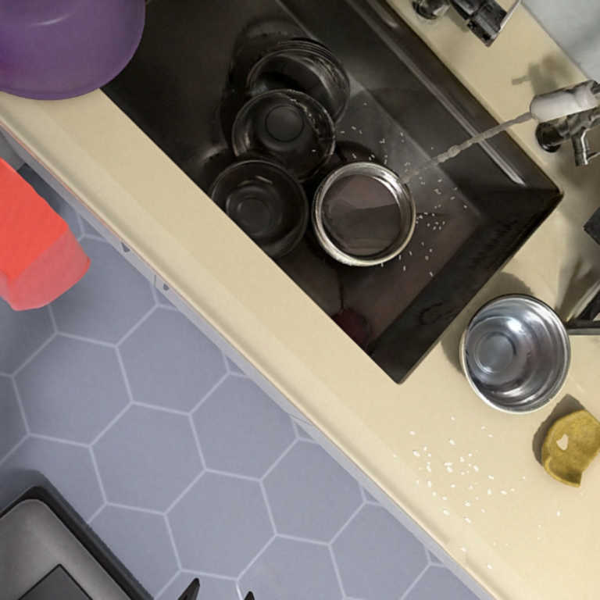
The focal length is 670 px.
[INFO] depth reading for the tap spout @ (539, 105): 62.1 cm.
[INFO] depth reading for the yellow sponge @ (574, 426): 88.0 cm.
[INFO] depth reading for the metal bowl @ (520, 355): 88.0 cm.
[INFO] depth reading for the tap handle @ (494, 16): 80.2 cm.
[INFO] depth reading for the steel tap @ (571, 129): 83.4 cm.
[INFO] depth reading for the spot at (378, 211): 102.3 cm.
[INFO] depth to the spot at (321, 153): 102.6 cm.
[INFO] camera depth of the spot at (250, 151): 103.4 cm.
